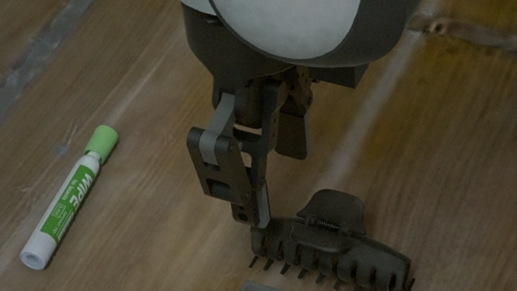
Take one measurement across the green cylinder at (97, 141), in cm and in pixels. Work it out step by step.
Real size ≈ 1.6 cm
Opposite edges: (90, 138), (111, 149)
Size in pixels = sqrt((111 - 90)^2 + (149 - 138)^2) = 24 px
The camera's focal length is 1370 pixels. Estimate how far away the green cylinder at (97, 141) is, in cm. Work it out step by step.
Depth = focal length * real size / size in pixels = 1370 * 1.6 / 24 = 91.3 cm
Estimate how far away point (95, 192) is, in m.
0.939
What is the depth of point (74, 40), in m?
1.055
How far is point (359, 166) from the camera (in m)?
0.935
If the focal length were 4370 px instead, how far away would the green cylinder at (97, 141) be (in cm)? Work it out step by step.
Depth = focal length * real size / size in pixels = 4370 * 1.6 / 24 = 291.3 cm
